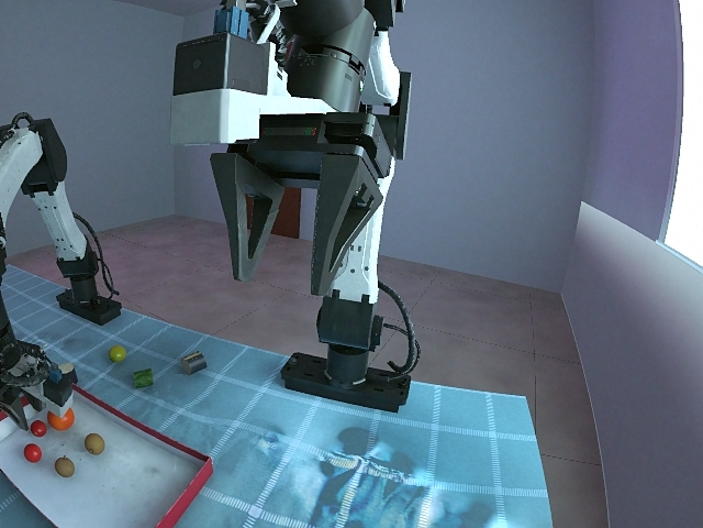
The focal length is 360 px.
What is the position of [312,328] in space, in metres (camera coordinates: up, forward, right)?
(-0.353, 1.939, -0.214)

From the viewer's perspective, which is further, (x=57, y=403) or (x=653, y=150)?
(x=653, y=150)

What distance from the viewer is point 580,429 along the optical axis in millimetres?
1190

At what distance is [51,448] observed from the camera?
31.4 cm

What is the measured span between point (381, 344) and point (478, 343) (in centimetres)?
55.6

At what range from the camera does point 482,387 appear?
150.0 centimetres

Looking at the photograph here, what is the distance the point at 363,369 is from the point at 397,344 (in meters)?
1.37

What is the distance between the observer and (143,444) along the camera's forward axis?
373mm

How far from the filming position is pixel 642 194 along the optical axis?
1207 mm

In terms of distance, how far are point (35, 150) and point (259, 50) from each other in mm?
479

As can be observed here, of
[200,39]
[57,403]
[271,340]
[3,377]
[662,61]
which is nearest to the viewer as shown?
[200,39]

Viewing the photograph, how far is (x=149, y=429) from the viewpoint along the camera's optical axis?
37.1 cm

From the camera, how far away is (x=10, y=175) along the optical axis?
29.9 cm

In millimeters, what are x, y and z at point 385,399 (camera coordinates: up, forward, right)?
(-198, 495, 49)

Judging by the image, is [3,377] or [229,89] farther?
[3,377]

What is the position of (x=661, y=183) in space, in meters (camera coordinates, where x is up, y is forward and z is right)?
(0.314, 1.001, 1.206)

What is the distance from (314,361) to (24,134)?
0.58m

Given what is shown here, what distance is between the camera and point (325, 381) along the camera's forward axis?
52.1 cm

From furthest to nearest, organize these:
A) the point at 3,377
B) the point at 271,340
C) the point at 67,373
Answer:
the point at 271,340 → the point at 67,373 → the point at 3,377

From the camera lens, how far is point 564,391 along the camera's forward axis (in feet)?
4.77

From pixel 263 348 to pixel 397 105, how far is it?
1468 millimetres

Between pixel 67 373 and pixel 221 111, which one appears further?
pixel 67 373

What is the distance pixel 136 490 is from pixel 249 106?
423mm
